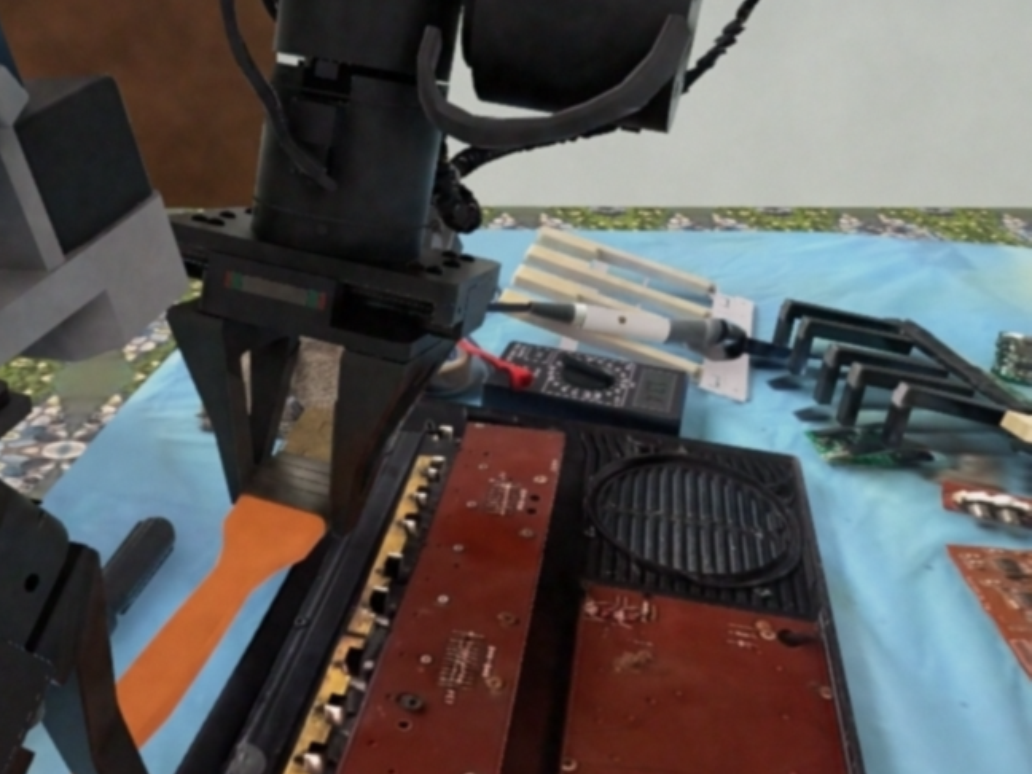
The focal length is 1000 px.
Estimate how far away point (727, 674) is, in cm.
40.4
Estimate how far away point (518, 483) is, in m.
0.49
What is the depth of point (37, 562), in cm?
12.6
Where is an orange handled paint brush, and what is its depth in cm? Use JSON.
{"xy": [273, 526], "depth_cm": 33.0}
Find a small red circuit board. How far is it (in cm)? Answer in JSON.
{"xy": [977, 507], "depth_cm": 51.2}
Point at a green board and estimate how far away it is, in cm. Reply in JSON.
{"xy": [852, 446], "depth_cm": 56.5}
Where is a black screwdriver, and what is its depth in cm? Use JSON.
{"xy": [153, 550], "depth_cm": 44.5}
